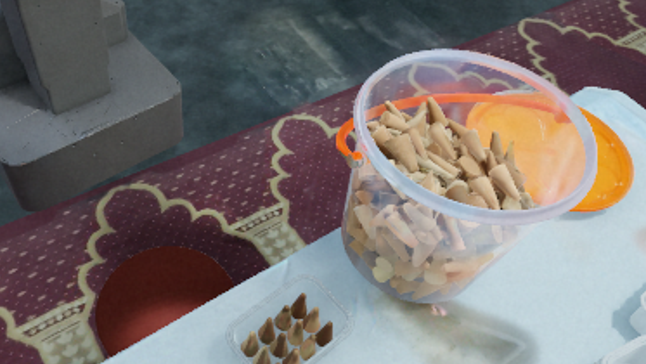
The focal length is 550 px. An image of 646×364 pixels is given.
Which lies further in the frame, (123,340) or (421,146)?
(123,340)

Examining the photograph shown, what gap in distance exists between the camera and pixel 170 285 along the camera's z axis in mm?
946

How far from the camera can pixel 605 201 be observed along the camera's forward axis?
2.349 ft

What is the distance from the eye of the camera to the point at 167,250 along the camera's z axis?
3.241 feet

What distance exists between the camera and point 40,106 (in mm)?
1295

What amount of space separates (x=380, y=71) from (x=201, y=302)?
1.906 ft

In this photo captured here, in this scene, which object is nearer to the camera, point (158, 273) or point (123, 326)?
point (123, 326)

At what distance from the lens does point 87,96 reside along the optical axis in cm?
132.1

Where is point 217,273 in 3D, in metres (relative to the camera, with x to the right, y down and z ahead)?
(-0.193, 0.166, 0.979)

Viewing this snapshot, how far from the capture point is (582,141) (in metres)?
0.516

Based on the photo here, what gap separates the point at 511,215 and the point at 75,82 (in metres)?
1.143

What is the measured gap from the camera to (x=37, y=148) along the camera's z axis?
1215 millimetres

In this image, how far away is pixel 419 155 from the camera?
0.569m

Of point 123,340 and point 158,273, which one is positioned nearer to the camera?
point 123,340

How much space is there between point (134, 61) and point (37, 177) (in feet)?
1.403

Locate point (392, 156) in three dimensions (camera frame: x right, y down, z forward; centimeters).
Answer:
(6.6, -2.5, 55.4)

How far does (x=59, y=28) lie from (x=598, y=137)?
1045 millimetres

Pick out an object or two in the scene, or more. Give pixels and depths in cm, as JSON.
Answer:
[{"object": "clear bucket", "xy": [468, 99], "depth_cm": 60.3}]
